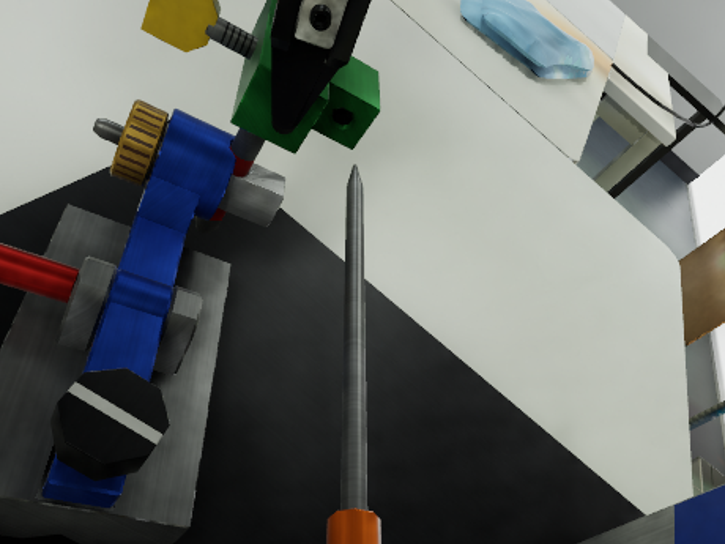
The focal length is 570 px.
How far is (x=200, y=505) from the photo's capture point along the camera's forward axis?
0.645 feet

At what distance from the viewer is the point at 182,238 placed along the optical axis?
20.7cm

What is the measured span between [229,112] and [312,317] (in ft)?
0.618

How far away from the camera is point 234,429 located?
22.3 centimetres

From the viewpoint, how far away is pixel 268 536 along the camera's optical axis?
202 millimetres

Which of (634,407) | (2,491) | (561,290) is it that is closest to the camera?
(2,491)

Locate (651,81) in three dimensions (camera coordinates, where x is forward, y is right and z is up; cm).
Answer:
(153.4, 74.4, 48.0)

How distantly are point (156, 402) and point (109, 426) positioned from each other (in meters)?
0.013

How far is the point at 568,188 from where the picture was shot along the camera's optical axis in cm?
68.2

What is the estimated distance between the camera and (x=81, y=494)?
142 mm

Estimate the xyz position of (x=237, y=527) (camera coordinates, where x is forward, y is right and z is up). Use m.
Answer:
(0.198, -0.045, -0.093)

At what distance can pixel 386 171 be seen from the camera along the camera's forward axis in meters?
0.473

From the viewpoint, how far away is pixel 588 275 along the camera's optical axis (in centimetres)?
56.0

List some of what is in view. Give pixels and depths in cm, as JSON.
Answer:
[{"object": "rocker", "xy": [101, 447], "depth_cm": 12.7}, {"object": "blue folded cloth", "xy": [553, 46], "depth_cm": 95.1}, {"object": "pin", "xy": [29, 265], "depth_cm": 17.1}, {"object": "nut", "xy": [142, 152], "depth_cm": 20.0}]

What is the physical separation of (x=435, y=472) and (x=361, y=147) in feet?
0.947

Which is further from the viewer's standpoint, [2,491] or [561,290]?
[561,290]

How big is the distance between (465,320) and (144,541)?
10.76 inches
